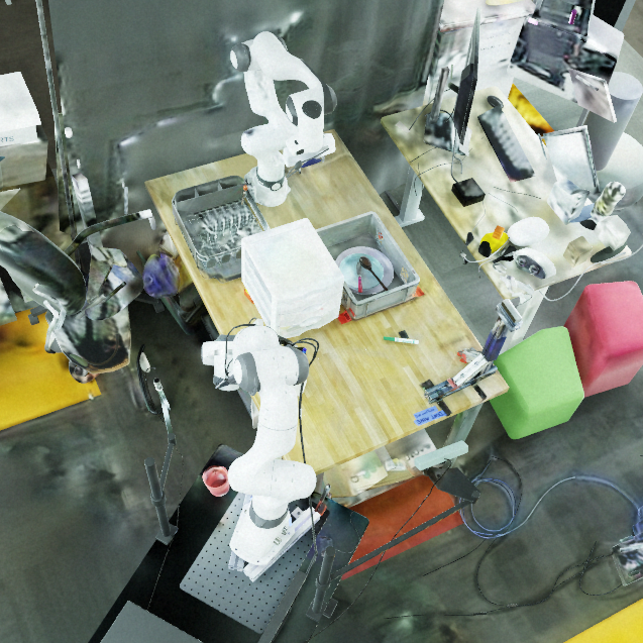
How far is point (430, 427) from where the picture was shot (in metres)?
3.877

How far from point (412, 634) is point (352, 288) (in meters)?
1.422

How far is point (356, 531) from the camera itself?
2.768 meters

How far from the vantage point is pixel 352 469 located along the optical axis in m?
3.425

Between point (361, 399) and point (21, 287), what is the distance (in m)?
1.653

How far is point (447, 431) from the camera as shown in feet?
12.700

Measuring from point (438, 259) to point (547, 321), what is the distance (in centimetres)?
66.0

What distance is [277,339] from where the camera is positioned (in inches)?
95.48

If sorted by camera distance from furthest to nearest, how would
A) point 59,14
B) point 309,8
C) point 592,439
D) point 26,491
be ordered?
point 592,439
point 26,491
point 309,8
point 59,14

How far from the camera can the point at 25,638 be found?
10.607ft

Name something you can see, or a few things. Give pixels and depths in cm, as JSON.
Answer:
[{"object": "lilac plate", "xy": [388, 274], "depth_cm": 339.9}, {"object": "red cup", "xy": [216, 485], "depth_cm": 283.2}, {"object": "grey storage bin", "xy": [339, 232], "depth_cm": 342.5}]

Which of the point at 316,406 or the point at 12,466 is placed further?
the point at 12,466

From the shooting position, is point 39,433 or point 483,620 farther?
point 39,433

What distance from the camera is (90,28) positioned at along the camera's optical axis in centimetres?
297.7

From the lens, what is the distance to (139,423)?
3.786 m

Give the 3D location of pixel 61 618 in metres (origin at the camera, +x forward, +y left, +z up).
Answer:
(3.284, 1.026, -1.170)

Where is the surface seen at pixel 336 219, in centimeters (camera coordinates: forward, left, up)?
(355.7, -6.5, 43.5)

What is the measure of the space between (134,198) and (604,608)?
8.831 ft
